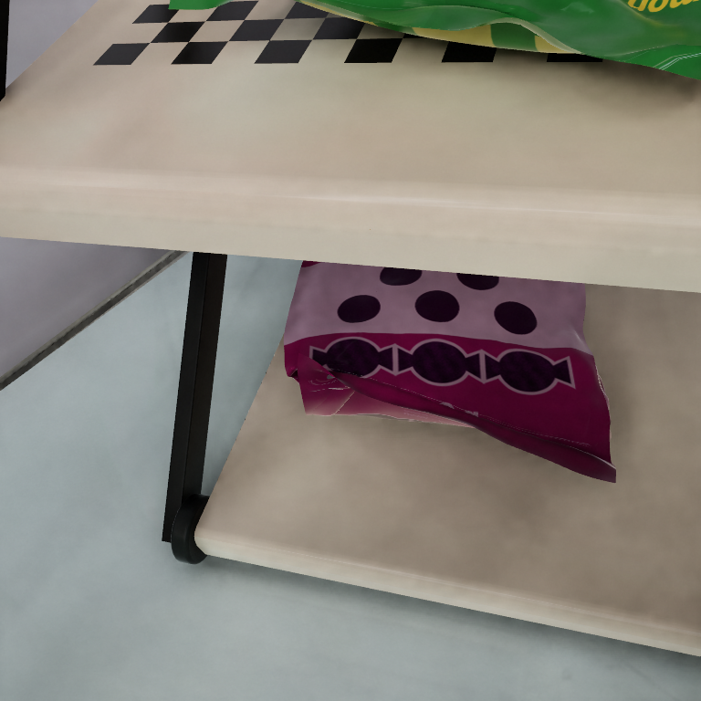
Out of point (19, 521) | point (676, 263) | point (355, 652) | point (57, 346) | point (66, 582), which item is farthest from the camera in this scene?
point (57, 346)

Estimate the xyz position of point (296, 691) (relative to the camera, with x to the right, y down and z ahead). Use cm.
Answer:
(-2.3, 14.5, 30.7)

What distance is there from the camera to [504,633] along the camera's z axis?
1.016 ft

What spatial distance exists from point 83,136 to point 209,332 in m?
0.172

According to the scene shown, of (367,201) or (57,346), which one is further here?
(57,346)

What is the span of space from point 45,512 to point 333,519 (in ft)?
0.553

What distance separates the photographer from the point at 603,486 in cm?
31.7

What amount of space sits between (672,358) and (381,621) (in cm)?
19.0

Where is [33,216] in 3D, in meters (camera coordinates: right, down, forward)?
(-0.077, -0.033, 0.176)

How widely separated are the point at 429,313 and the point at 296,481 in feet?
0.338

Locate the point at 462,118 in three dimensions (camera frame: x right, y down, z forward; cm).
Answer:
(2.4, -5.0, 15.6)

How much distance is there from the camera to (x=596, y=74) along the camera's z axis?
0.159 metres

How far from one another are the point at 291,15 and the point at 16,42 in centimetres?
32.9

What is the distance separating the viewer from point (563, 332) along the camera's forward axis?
12.32 inches

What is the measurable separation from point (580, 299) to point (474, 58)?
18.3 centimetres

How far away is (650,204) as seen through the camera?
0.427 feet

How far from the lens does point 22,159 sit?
0.567 ft

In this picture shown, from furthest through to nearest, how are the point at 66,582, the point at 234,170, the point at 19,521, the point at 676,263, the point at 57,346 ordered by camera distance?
the point at 57,346 > the point at 19,521 > the point at 66,582 > the point at 234,170 > the point at 676,263

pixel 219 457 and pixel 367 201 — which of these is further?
pixel 219 457

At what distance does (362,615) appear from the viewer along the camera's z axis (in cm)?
32.4

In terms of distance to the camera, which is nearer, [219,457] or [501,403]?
[501,403]

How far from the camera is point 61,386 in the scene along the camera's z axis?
45.1 cm

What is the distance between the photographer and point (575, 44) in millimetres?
138
